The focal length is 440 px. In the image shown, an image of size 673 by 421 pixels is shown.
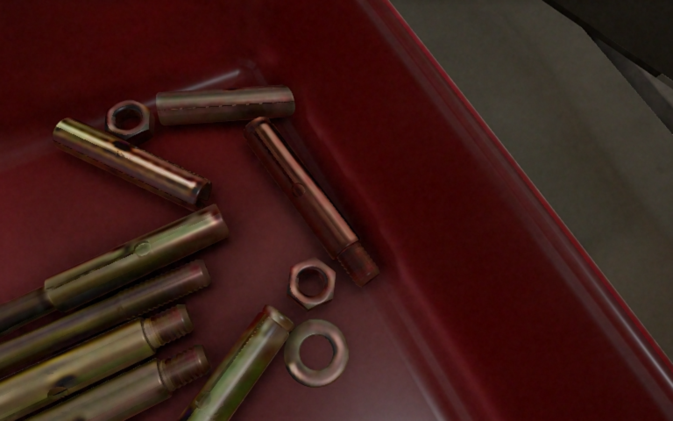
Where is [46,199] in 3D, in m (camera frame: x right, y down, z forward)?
(-0.078, -0.003, 0.118)

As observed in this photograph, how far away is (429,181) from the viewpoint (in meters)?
0.097

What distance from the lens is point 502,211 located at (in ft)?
0.280

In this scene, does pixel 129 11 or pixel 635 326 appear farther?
pixel 129 11

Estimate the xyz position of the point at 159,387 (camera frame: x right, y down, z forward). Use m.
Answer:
(-0.038, 0.038, 0.096)

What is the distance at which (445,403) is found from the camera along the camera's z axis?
0.356 feet

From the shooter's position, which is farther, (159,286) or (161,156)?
(161,156)

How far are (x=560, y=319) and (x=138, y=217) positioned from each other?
0.340ft

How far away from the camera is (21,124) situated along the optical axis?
0.119m

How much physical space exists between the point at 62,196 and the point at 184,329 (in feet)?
0.170

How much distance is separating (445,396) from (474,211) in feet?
0.162

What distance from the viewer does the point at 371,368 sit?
11.0 centimetres

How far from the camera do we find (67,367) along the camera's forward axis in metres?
0.095

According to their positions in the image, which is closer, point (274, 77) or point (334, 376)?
point (334, 376)

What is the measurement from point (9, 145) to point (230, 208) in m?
0.062

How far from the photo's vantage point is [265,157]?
0.121m

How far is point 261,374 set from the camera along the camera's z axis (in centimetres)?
10.7
